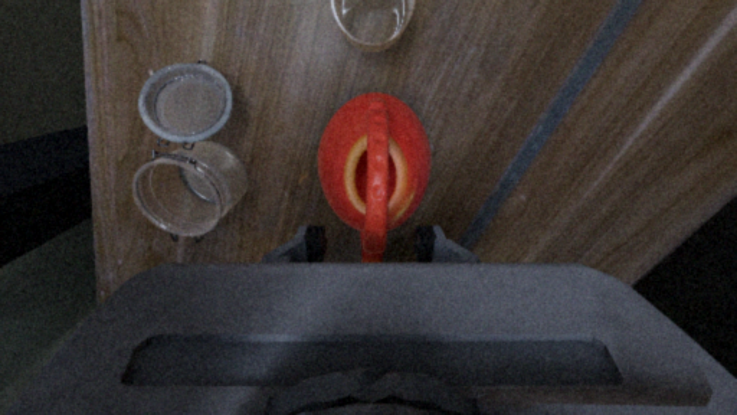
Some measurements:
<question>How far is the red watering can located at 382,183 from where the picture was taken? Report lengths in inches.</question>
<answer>7.3 in</answer>
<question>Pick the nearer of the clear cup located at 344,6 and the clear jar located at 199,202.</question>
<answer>The clear cup</answer>
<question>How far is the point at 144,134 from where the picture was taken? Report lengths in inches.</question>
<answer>12.3 in</answer>
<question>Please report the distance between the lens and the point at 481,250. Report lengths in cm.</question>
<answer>38.1 cm</answer>
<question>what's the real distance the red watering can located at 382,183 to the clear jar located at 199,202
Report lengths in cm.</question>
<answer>26.4 cm</answer>
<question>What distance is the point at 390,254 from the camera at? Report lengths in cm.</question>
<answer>38.6 cm</answer>
